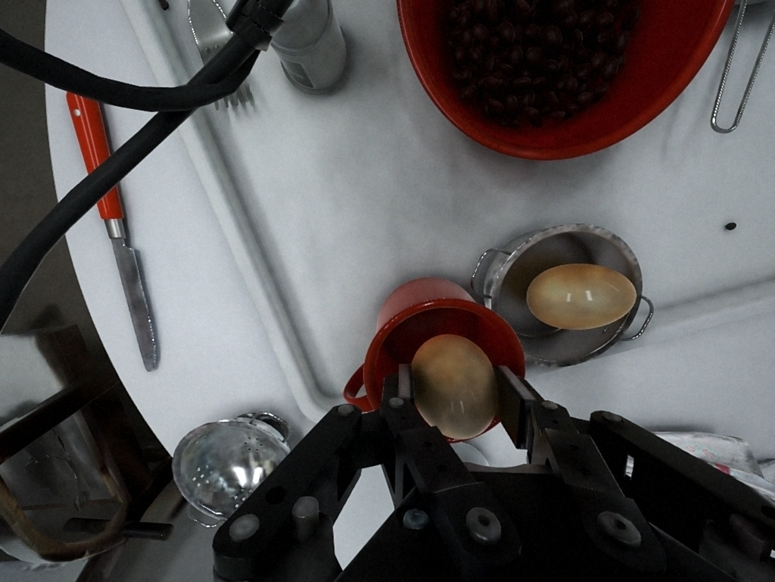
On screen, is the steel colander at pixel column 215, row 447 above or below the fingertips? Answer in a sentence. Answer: In the shot, the steel colander at pixel column 215, row 447 is below the fingertips.
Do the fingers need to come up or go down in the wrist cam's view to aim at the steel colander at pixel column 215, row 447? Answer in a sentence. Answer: To be aimed dead at the steel colander at pixel column 215, row 447, I should move in my camera view down.
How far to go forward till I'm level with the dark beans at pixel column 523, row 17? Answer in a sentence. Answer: Measured along the approach axis, the fingertips are short of the dark beans at pixel column 523, row 17 by 5.1 cm.
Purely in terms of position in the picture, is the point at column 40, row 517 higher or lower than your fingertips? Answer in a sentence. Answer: In the picture, the point at column 40, row 517 appears lower than the fingertips.
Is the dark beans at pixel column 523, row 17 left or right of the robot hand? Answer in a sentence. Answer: Relative to my fingers, the dark beans at pixel column 523, row 17 are on my right.
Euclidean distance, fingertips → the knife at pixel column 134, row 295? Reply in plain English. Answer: Distance from the fingertips to the knife at pixel column 134, row 295: 25.2 cm.
